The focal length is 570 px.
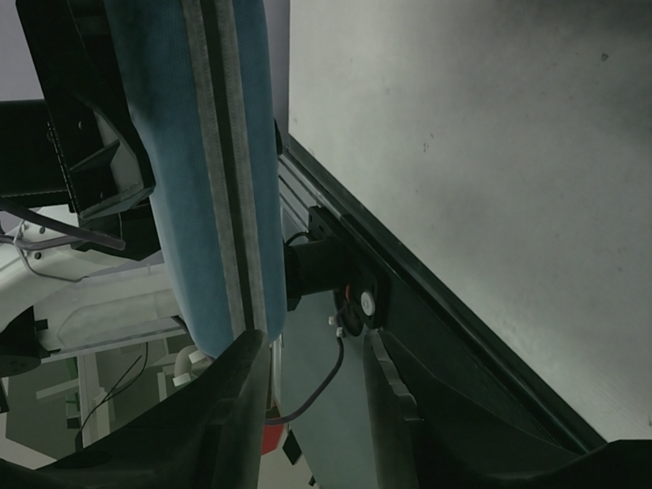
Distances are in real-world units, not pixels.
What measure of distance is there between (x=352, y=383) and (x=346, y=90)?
379 mm

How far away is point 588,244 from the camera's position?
35.6 centimetres

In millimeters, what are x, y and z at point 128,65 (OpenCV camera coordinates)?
(-63, -57, 181)

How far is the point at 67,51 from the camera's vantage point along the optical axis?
9.61 inches

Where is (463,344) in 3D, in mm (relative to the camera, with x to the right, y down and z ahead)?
(122, 89, 506)

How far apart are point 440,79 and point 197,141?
13.48 inches

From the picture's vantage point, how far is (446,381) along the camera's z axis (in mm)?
534

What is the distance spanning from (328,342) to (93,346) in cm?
40.9

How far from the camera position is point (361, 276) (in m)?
0.641

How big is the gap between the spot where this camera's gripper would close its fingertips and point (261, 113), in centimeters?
7.6

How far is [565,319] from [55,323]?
45.6 centimetres

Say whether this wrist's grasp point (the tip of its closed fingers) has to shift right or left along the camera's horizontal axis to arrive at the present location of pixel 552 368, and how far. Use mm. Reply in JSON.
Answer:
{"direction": "right", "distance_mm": 163}

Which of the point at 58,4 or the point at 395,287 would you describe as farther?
the point at 395,287

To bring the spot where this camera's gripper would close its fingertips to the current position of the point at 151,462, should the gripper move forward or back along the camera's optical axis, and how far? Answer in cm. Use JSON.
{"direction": "back", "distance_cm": 7.4}

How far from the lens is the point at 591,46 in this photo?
0.331 metres

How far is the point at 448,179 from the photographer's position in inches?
19.12

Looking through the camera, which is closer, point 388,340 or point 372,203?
point 388,340

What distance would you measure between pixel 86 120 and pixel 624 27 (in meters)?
0.282

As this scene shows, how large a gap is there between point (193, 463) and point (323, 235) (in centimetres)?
65.5

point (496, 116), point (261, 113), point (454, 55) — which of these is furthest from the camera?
point (454, 55)

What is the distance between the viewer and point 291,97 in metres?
0.816

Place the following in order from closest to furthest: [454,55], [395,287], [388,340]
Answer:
[388,340]
[454,55]
[395,287]

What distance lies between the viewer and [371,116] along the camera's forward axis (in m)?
0.598

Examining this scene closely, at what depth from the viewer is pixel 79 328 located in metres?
0.567

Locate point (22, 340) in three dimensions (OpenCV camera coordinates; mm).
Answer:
(-285, 91, 536)

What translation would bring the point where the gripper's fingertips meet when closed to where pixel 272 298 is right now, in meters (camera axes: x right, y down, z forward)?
(-0.019, 0.002, 0.087)

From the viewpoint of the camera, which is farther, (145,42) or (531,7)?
(531,7)
